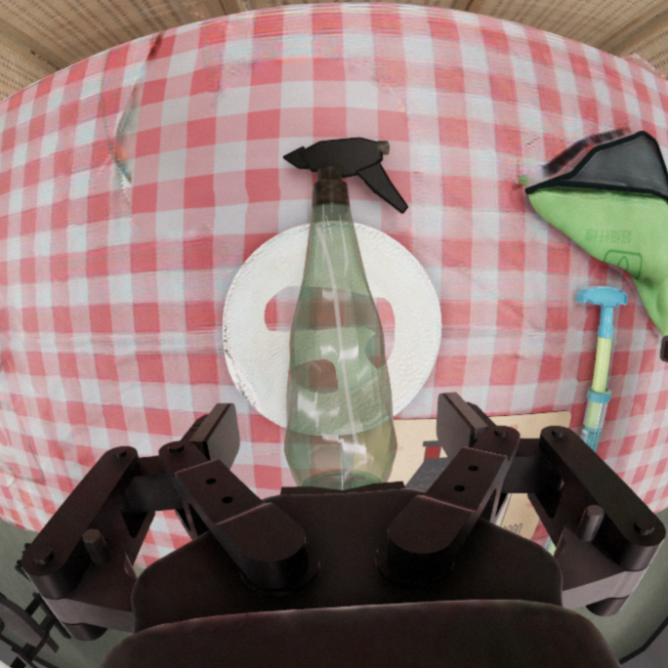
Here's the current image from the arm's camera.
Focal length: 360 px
- depth from camera for the green spray bottle near (344, 396)
I need it in inches.
- 9.8 inches
- How far away from the viewer does the spot at (612, 182) sit, in inches?
- 11.3 inches
- Which is closer: the spot at (544, 7), the spot at (565, 500)?
- the spot at (565, 500)
- What's the camera depth reading for the spot at (425, 502), in inches?
- 2.5 inches
- I need to know which of the spot at (585, 489) and the spot at (147, 487) is farther from the camera.
- the spot at (147, 487)
- I'd like to know the distance between the green spray bottle near (344, 396) and the spot at (585, 489). I need it in inches.
- 7.5 inches
- From the camera, how far is the spot at (483, 467), in inches?
- 3.0 inches
